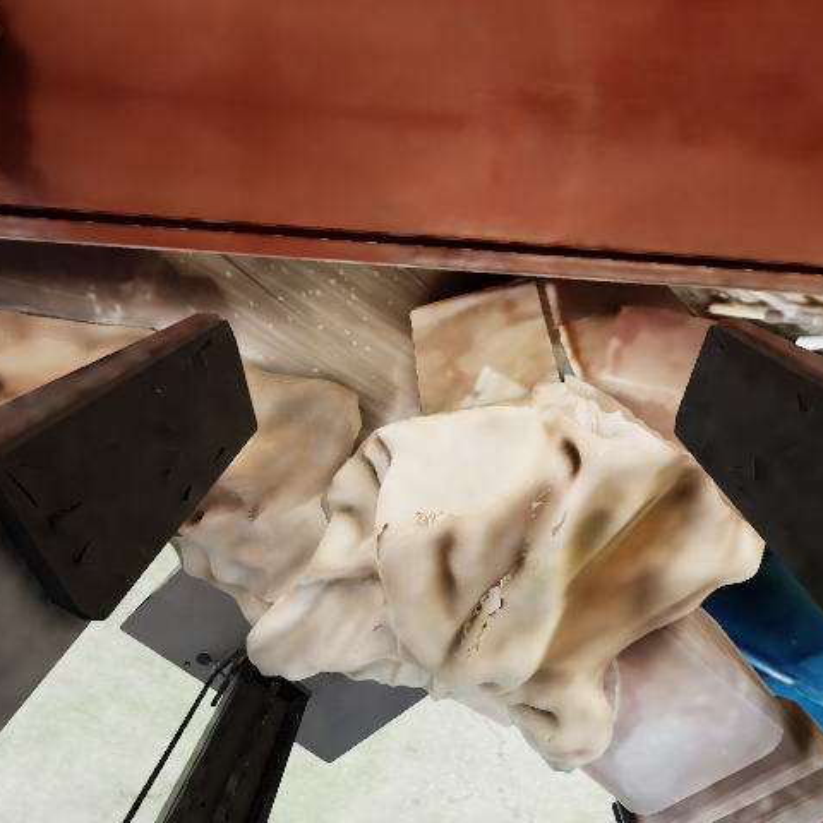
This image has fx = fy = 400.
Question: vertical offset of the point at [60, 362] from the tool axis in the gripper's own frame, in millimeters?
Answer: 38 millimeters down

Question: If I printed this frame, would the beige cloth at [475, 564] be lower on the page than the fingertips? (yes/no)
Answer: Yes

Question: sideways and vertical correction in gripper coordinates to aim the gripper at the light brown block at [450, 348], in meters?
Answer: 0.005 meters to the left / 0.033 meters down

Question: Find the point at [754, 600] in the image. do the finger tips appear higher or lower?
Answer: Higher

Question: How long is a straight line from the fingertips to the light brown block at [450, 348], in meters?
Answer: 0.106 meters

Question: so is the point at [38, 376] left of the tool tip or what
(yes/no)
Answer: Yes

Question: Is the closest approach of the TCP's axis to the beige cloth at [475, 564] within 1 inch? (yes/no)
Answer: No

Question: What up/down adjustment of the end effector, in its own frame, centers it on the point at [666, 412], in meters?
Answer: 0.073 meters down

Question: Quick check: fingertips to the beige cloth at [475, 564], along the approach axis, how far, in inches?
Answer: 0.3 inches

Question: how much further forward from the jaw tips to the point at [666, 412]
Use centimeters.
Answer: 11.2 centimeters

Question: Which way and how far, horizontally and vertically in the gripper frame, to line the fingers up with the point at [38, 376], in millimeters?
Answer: 182 millimeters to the left / 39 millimeters down

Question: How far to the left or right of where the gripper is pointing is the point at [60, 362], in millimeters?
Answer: 182 millimeters to the left

